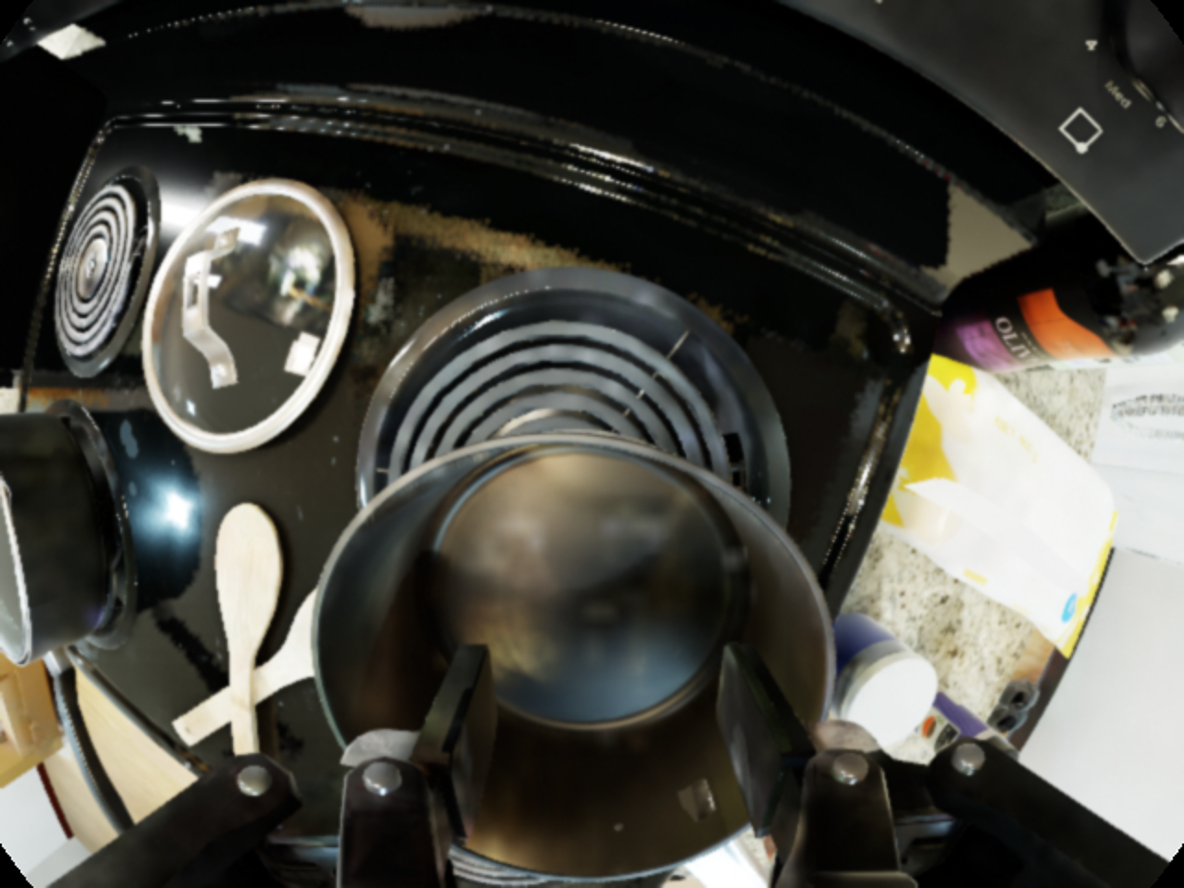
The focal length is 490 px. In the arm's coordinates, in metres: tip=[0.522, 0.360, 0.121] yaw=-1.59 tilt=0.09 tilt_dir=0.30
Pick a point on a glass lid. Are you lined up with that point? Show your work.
Glass lid: pixel (206, 367)
Spot straight below the gripper: (607, 532)
Error right in the picture ~ -0.238 m
Error up in the picture ~ 0.090 m
Picture right, in the arm's axes = (cos(yaw), sin(yaw)) = (cos(-1.59), sin(-1.59)) = (-0.019, -1.000)
Picture up, in the arm's axes = (-sin(yaw), cos(yaw)) = (1.000, -0.019)
Move = error right * picture right + error up * picture up = -0.238 * (-0.019, -1.000) + 0.090 * (1.000, -0.019) = (0.095, 0.236) m
New position = tip + move = (0.522, 0.360) + (0.095, 0.236) = (0.617, 0.596) m
Length of the move = sqrt(0.095**2 + 0.236**2) = 0.254 m
Lined up (within 0.02 m)? 0.254 >= 0.02, so no
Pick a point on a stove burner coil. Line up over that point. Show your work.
Stove burner coil: pixel (498, 369)
Spot straight below the gripper: (607, 532)
Error right in the picture ~ -0.053 m
Error up in the picture ~ 0.080 m
Picture right, in the arm's axes = (cos(yaw), sin(yaw)) = (cos(-1.59), sin(-1.59)) = (-0.019, -1.000)
Picture up, in the arm's axes = (-sin(yaw), cos(yaw)) = (1.000, -0.019)
Move = error right * picture right + error up * picture up = -0.053 * (-0.019, -1.000) + 0.080 * (1.000, -0.019) = (0.081, 0.051) m
New position = tip + move = (0.522, 0.360) + (0.081, 0.051) = (0.603, 0.411) m
Length of the move = sqrt(0.081**2 + 0.051**2) = 0.096 m
Lined up to begin with (within 0.02 m)? 0.096 >= 0.02, so no
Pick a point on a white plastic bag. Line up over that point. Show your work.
White plastic bag: pixel (959, 465)
Spot straight below the gripper: (607, 532)
Error right in the picture ~ 0.220 m
Error up in the picture ~ 0.029 m
Picture right, in the arm's axes = (cos(yaw), sin(yaw)) = (cos(-1.59), sin(-1.59)) = (-0.019, -1.000)
Picture up, in the arm's axes = (-sin(yaw), cos(yaw)) = (1.000, -0.019)
Move = error right * picture right + error up * picture up = 0.220 * (-0.019, -1.000) + 0.029 * (1.000, -0.019) = (0.025, -0.221) m
New position = tip + move = (0.522, 0.360) + (0.025, -0.221) = (0.547, 0.139) m
Length of the move = sqrt(0.025**2 + (-0.221)**2) = 0.222 m
Lined up to begin with (within 0.02 m)? 0.222 >= 0.02, so no
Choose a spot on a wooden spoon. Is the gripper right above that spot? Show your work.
Wooden spoon: pixel (239, 578)
Spot straight below the gripper: (607, 532)
Error right in the picture ~ -0.230 m
Error up in the picture ~ -0.041 m
Picture right, in the arm's axes = (cos(yaw), sin(yaw)) = (cos(-1.59), sin(-1.59)) = (-0.019, -1.000)
Picture up, in the arm's axes = (-sin(yaw), cos(yaw)) = (1.000, -0.019)
Move = error right * picture right + error up * picture up = -0.230 * (-0.019, -1.000) + (-0.041) * (1.000, -0.019) = (-0.037, 0.231) m
New position = tip + move = (0.522, 0.360) + (-0.037, 0.231) = (0.485, 0.591) m
Length of the move = sqrt((-0.037)**2 + 0.231**2) = 0.234 m
Lined up (within 0.02 m)? 0.234 >= 0.02, so no
